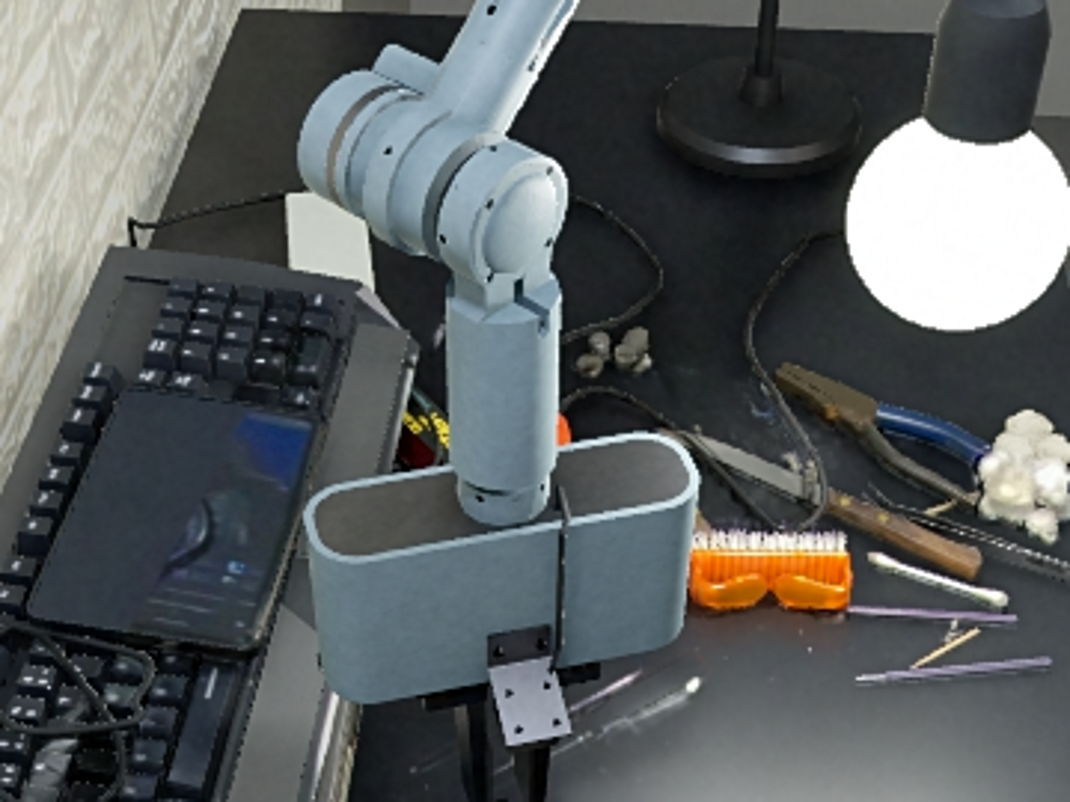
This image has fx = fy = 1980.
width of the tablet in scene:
11.1 centimetres
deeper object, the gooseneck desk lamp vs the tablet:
The tablet
